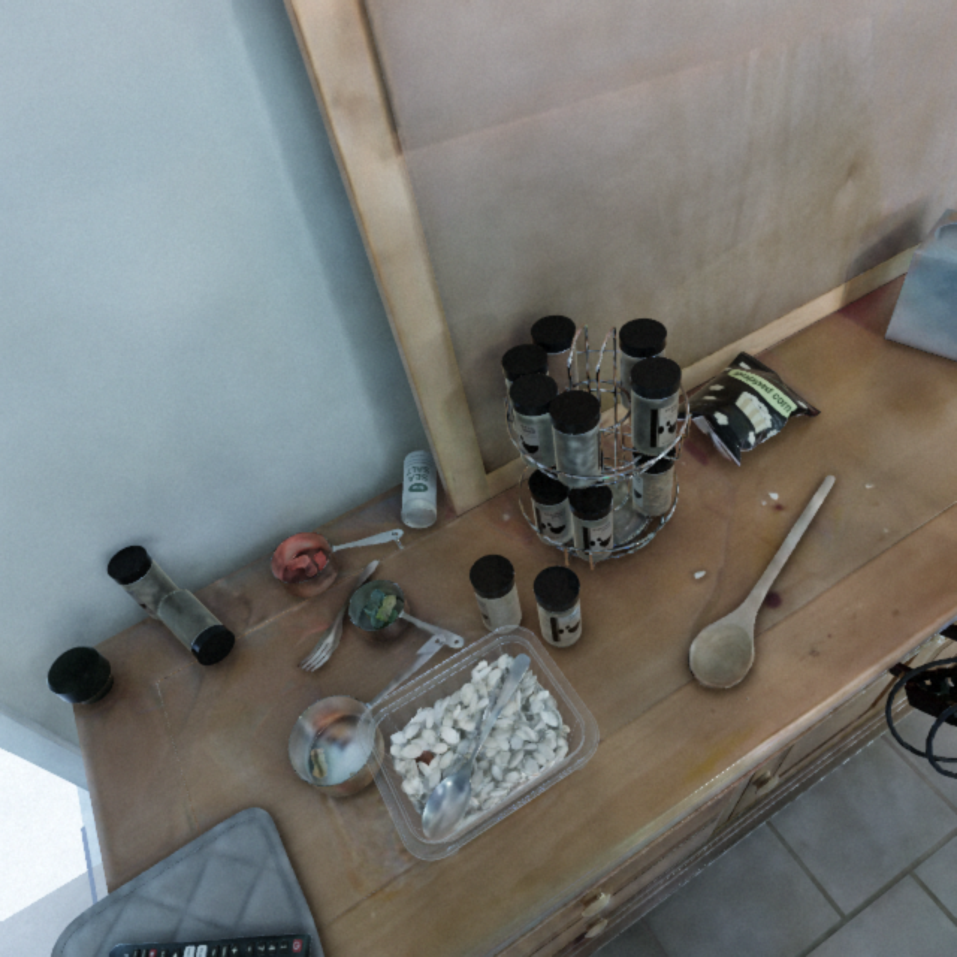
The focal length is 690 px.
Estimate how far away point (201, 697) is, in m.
0.738
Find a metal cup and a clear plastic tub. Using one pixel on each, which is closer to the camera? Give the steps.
Metal cup: pixel (280, 571), depth ~ 81.8 cm
Clear plastic tub: pixel (376, 725), depth ~ 62.8 cm
Comparison: 62.8 < 81.8
Answer: clear plastic tub
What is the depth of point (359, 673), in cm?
72.9
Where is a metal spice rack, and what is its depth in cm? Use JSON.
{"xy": [628, 519], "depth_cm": 78.8}
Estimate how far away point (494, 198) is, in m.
0.613
